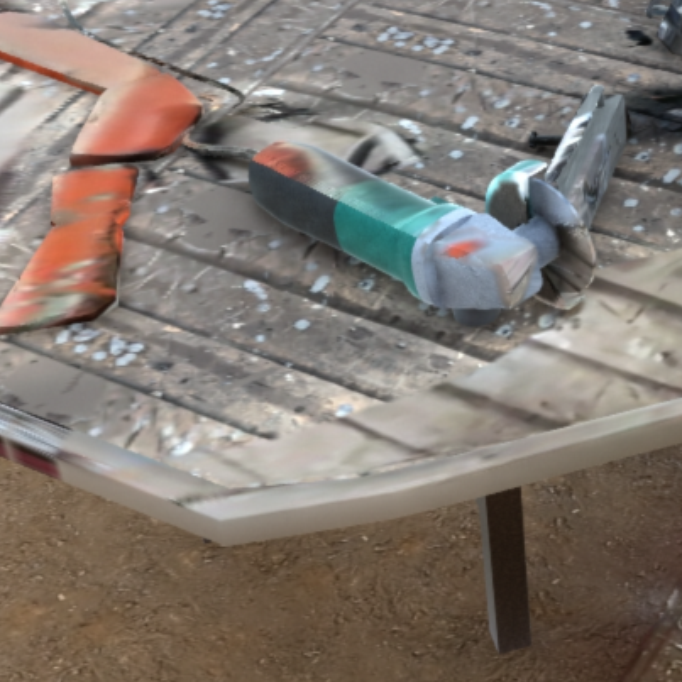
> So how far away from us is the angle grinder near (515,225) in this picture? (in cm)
145 centimeters
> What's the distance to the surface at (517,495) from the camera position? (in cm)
200 centimeters
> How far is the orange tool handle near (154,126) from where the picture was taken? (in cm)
171 centimeters
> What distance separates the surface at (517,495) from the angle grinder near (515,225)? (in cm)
61 centimeters
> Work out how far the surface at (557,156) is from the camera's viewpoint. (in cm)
155 centimeters
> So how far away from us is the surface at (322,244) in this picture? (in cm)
157 centimeters
